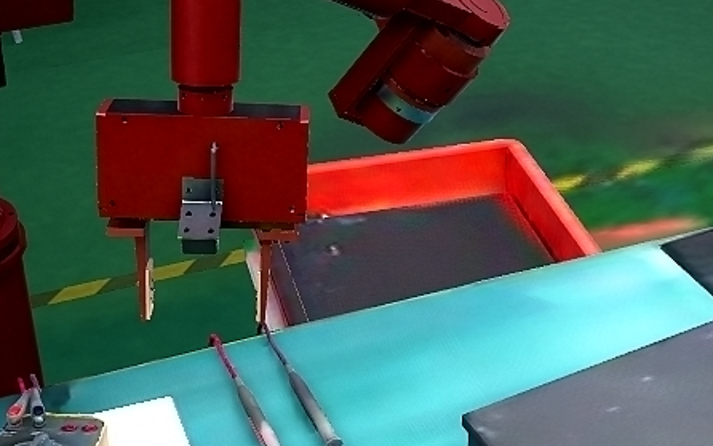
> Report the point-to-point distance between the point at (422, 403) and the red-tipped multimeter probe at pixel (246, 398). Use m.
0.145 meters
> Report the point-to-point distance between the point at (689, 277) and the point at (365, 77). Use m.
0.390 meters
> Report the point-to-point distance between the point at (424, 103) and the point at (581, 349). Use m.
0.260 meters
